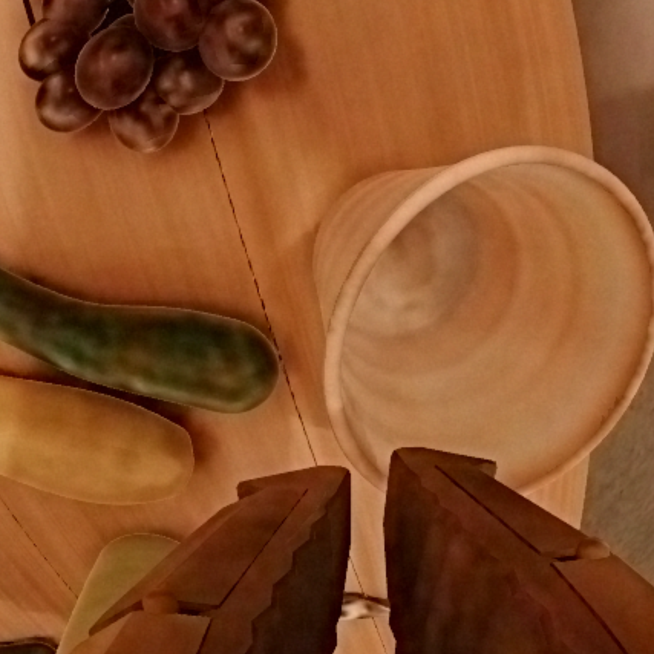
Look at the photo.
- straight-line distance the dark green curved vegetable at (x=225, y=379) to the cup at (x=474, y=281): 10.2 cm
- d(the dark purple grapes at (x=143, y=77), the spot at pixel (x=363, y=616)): 28.9 cm
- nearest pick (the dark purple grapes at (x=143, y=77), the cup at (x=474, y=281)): the dark purple grapes
